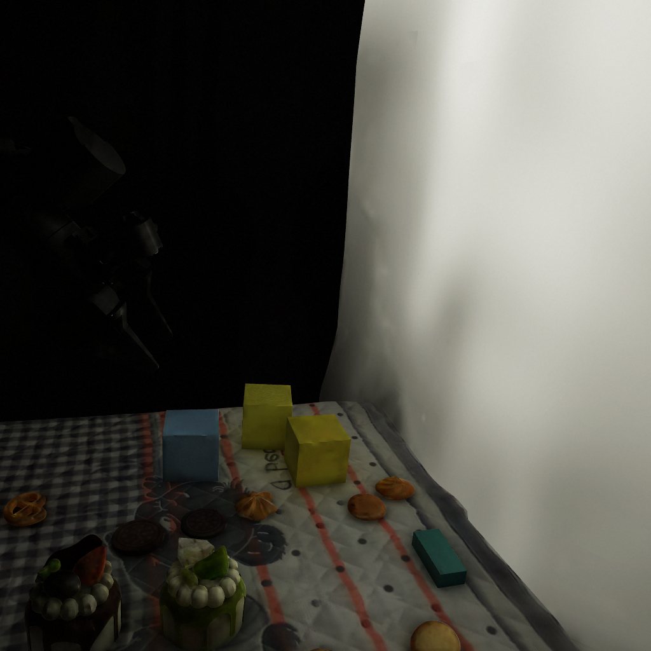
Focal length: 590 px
the green cake near (x=198, y=608) vs the yellow cube near (x=322, y=463) nearer	green cake
the brown pretzel near (x=24, y=517) distance from viewpoint (centimeters)	56.8
farther from viewpoint the chocolate strawberry cake near (x=61, y=597) vs the orange brown cookie near (x=377, y=510)	orange brown cookie
the surface at (x=75, y=180) or the yellow block near (x=269, y=435) farther away	yellow block near (x=269, y=435)
farther target (the blue cube near (x=191, y=461), the surface at (x=73, y=134))	blue cube near (x=191, y=461)
farther object (the surface at (x=160, y=641) | the orange flower cookie near (x=252, y=510))	orange flower cookie near (x=252, y=510)
camera depth of the surface at (x=40, y=180) (centimeters)	52.8
the chocolate strawberry cake near (x=61, y=597) → the surface at (x=75, y=180) length (centimeters)	34.4
